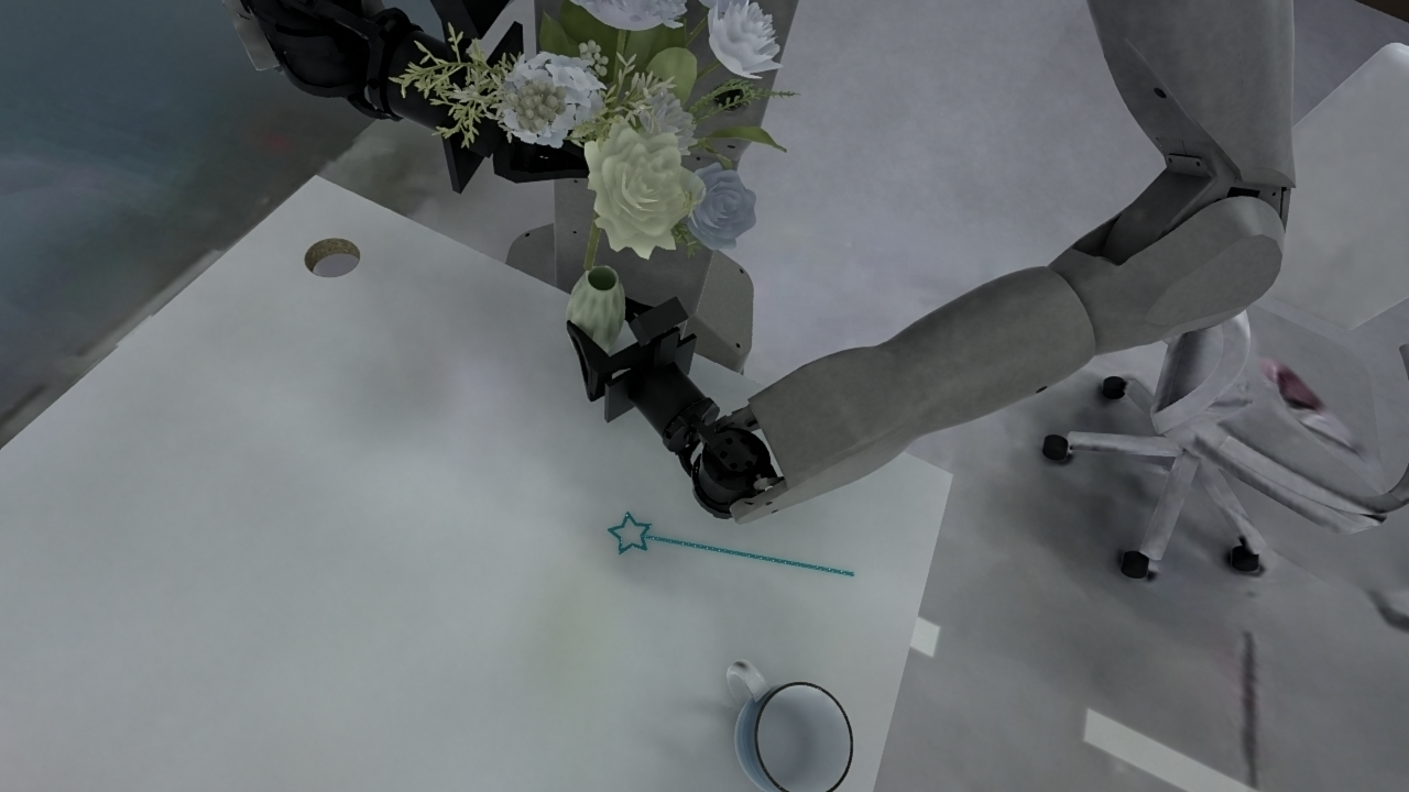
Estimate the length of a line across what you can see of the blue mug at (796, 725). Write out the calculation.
Actual size ≈ 8.8 cm
Edge pixels: (736, 725), (850, 725)
Apparent size = 850 - 736 = 114 px
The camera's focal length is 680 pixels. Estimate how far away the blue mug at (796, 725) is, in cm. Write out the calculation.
Depth = focal length * actual size / apparent size = 680 * 8.8 / 114 = 52.5 cm
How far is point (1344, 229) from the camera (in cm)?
135.9
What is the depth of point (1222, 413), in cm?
131.1
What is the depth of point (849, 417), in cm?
55.6
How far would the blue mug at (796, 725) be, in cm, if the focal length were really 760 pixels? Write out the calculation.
Depth = focal length * actual size / apparent size = 760 * 8.8 / 114 = 58.7 cm
